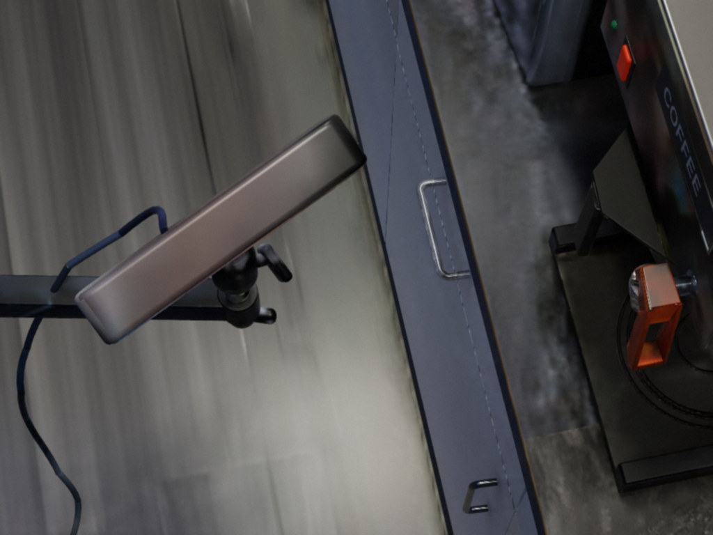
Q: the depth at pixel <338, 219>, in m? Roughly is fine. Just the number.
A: 2.2
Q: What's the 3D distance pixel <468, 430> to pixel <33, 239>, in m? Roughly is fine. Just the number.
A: 0.9
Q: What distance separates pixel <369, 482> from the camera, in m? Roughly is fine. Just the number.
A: 2.0
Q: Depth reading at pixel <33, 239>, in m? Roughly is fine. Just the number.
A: 2.2
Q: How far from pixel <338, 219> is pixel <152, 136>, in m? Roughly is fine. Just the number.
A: 0.3
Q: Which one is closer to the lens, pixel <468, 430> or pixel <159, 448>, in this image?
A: pixel <468, 430>
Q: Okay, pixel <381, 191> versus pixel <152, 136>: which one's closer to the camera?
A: pixel <381, 191>
